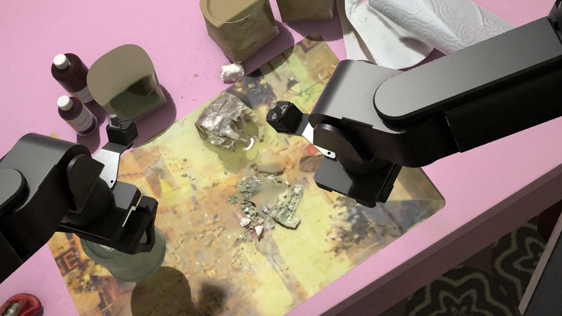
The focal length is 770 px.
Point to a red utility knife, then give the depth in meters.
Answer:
[26,303], 1.026 meters

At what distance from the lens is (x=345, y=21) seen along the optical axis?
111.3cm

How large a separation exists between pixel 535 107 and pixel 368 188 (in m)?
0.179

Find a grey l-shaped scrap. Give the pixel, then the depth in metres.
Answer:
[283, 216], 1.004 metres

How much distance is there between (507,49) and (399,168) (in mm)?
193

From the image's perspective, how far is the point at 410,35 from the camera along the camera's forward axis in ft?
3.511

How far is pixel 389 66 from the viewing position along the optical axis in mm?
1022

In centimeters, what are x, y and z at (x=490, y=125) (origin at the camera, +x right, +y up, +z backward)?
(16.8, 2.6, -61.8)

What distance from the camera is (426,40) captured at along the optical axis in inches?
40.79

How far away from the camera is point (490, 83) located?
58.6 centimetres

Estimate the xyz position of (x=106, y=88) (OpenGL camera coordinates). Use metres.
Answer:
(-0.247, 0.098, -1.090)

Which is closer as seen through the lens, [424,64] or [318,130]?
[424,64]

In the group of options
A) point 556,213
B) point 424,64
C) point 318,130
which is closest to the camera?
point 424,64

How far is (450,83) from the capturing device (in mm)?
598

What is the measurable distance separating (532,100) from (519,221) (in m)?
0.478

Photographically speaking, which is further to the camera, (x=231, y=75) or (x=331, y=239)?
(x=231, y=75)

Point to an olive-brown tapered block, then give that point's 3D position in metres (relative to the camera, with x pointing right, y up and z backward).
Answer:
(123, 94), at (-0.219, 0.088, -1.078)

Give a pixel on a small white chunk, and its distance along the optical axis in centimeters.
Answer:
(231, 73), 111.0 centimeters

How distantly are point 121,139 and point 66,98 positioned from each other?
0.256m

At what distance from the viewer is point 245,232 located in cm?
101.0

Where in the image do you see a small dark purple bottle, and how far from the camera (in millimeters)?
(77, 117), 1095 millimeters

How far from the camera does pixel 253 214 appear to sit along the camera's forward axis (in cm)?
101.8
